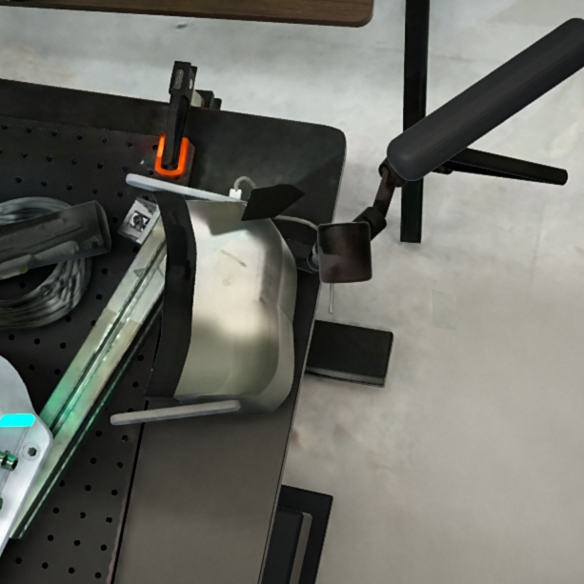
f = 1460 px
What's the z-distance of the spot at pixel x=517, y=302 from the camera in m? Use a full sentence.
The spot at pixel x=517, y=302 has a depth from the camera of 2.11m.
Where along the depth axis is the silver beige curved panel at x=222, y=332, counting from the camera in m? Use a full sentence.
The camera's distance to the silver beige curved panel at x=222, y=332 comes out to 1.20m.
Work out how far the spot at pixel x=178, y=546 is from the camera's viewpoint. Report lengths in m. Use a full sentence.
From the lens, the spot at pixel x=178, y=546 is about 1.32m away.
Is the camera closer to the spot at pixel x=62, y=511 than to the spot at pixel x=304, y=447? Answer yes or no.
yes
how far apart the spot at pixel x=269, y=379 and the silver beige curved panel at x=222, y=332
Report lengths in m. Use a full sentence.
distance from the spot at pixel x=269, y=379 to the silver beige curved panel at x=222, y=332 is roughly 0.06m
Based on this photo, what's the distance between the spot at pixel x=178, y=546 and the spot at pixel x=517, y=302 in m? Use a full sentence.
The distance of the spot at pixel x=178, y=546 from the spot at pixel x=517, y=302 is about 0.92m.
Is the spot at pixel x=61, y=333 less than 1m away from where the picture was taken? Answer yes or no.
no
